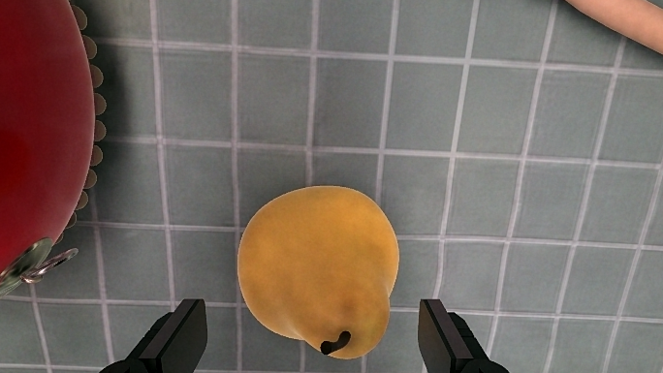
Q1. Between point 657,45 and the pear at 304,273, what's the distance?
A1. 200 mm

Q2. 220 mm: is the pear at 304,273 farther than that from the camera? (yes/no)
A2. no

Q3. Between point 371,81 and point 85,105, which is nearer the lens?
A3. point 85,105

Q4. Point 607,119 — depth?
A4. 197 mm

Q5. Point 84,371 or point 657,45: which one is nearer the camera?
A5. point 657,45

Q6. depth from camera for point 19,357
A6. 222 mm

Q7. Measure how far point 250,36 and point 84,371 are from each other.
A7. 228 mm

Q8. What's the distance to point 250,36 from the camera position?
A8. 182 mm

